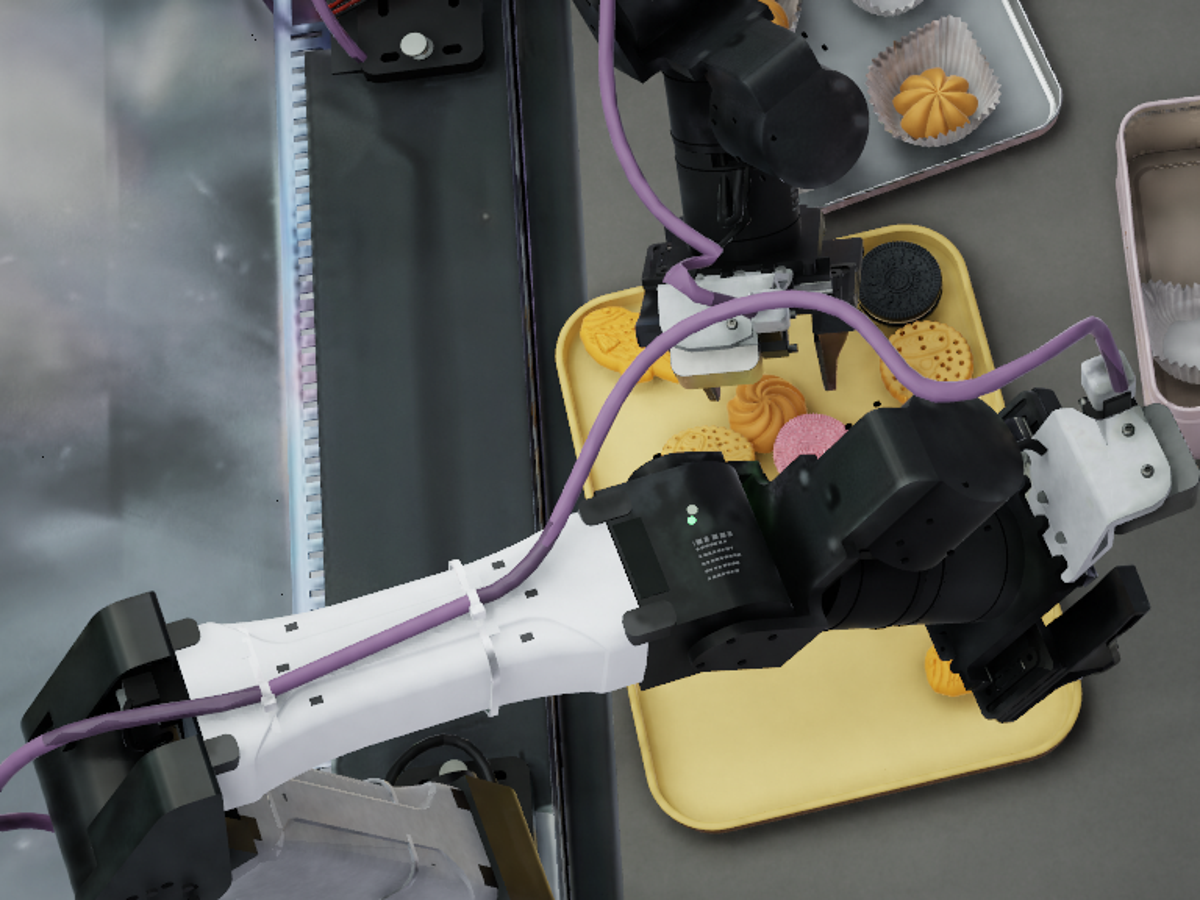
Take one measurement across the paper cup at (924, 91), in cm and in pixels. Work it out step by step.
True size ≈ 6.6 cm
Endpoints: (878, 118), (985, 56)
Size in pixels = √((985 - 878)² + (118 - 56)²) = 124 px
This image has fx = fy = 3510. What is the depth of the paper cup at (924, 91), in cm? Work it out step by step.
Distance from the camera = focal length · true size / size in pixels = 3510 · 6.6 / 124 = 186.8 cm
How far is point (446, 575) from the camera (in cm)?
138.9
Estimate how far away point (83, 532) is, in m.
1.88
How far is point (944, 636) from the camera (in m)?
1.54
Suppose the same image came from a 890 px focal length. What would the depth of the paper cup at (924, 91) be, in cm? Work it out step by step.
Distance from the camera = focal length · true size / size in pixels = 890 · 6.6 / 124 = 47.4 cm
